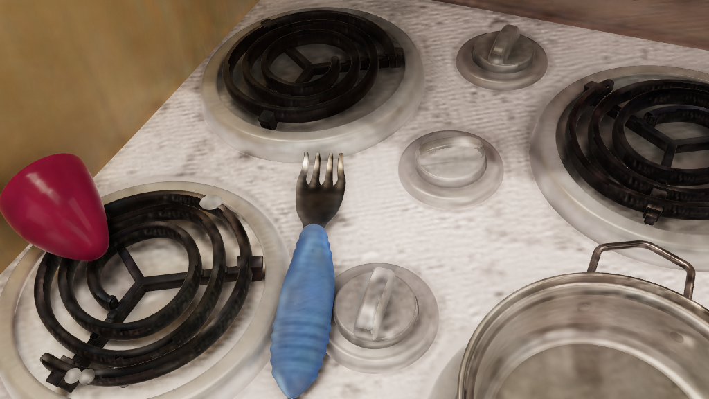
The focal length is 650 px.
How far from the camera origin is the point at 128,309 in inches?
11.27

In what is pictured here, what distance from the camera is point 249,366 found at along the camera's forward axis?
26.5 cm

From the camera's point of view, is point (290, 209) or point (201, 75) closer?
point (290, 209)

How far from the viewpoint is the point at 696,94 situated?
33.6 cm

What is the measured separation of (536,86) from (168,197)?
21.6cm

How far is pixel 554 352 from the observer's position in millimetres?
245

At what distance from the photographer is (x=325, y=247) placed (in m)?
0.293

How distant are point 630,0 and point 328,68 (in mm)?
183

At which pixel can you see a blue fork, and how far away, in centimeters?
(315, 279), 27.7 centimeters

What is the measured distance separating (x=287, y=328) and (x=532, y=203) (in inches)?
5.38

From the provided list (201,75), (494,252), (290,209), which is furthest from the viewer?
(201,75)

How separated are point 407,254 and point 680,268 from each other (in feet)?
0.395

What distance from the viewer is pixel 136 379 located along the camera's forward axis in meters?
0.257

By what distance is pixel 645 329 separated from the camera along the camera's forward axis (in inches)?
9.36

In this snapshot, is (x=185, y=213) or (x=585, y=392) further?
(x=185, y=213)

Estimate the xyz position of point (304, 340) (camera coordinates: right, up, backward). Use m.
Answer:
(-0.020, -0.057, -0.263)

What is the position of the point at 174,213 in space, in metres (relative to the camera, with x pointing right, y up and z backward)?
(-0.086, -0.006, -0.312)

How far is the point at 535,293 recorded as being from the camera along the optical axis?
232mm

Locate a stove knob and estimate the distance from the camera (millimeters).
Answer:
[448, 151], 323 millimeters
